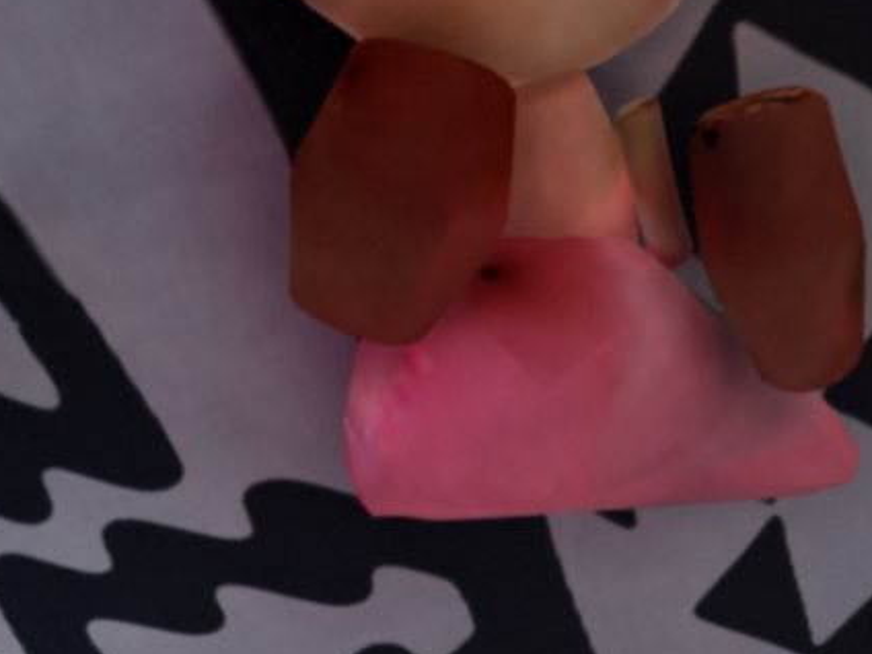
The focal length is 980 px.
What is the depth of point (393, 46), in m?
0.099
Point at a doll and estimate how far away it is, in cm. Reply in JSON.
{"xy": [445, 87], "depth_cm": 9.8}
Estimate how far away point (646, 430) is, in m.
0.127
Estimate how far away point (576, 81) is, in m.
0.113
